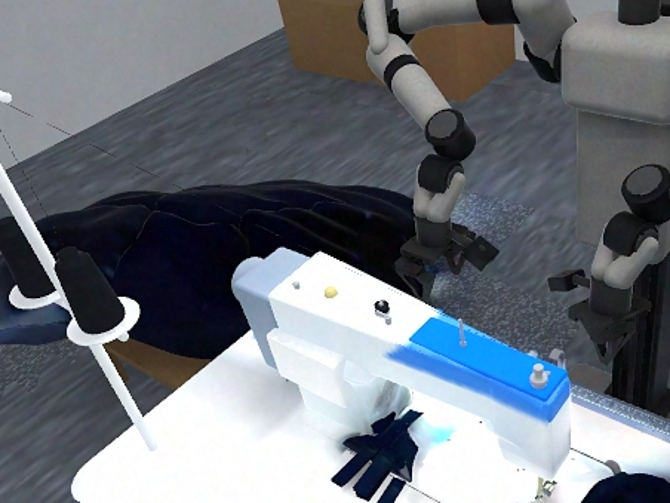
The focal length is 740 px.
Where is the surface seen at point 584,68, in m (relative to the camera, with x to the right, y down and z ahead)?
(0.377, -0.275, 1.103)

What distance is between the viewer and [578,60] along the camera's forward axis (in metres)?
1.10

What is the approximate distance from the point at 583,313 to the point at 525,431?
20.2 centimetres

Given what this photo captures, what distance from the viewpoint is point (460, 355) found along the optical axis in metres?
0.91

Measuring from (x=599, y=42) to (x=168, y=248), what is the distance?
1.22m

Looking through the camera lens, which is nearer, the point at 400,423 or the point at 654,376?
the point at 400,423

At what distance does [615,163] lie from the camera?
46.63 inches

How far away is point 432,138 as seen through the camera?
109.9cm

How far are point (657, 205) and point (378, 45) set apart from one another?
20.74 inches

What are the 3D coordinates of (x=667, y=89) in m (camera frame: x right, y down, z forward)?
(0.475, -0.232, 1.029)

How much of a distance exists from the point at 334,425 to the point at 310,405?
55 millimetres

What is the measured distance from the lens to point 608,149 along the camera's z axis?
1180 mm

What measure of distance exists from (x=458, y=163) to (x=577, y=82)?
22.6 cm

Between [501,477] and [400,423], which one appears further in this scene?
[400,423]

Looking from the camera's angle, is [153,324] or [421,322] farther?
[153,324]

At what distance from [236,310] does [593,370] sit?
3.116 feet

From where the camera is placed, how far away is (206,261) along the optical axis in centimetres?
189.8

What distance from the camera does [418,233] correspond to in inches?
45.18

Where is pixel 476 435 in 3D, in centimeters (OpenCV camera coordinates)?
(21.6, 28.3, 109.7)

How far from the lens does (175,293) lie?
6.253ft

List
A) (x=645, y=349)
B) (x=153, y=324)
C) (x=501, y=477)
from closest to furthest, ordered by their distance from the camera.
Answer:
(x=501, y=477) → (x=645, y=349) → (x=153, y=324)

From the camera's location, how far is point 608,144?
1.18 meters

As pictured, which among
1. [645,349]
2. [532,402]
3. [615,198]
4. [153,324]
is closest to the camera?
[532,402]
